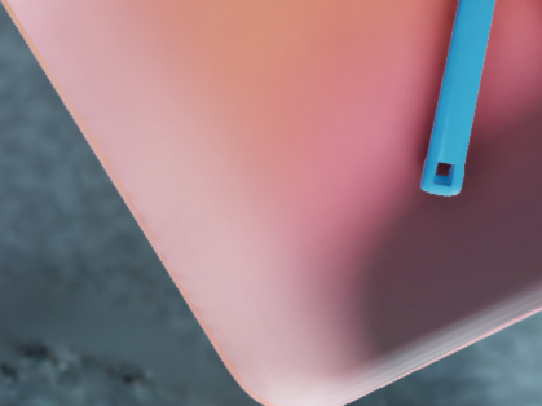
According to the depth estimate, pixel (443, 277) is 0.290 metres from the camera.
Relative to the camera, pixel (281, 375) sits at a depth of 0.298 metres.
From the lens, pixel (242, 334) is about 0.294 metres away.
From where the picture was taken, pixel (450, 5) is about 0.269 metres away.
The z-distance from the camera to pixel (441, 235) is 0.286 metres.
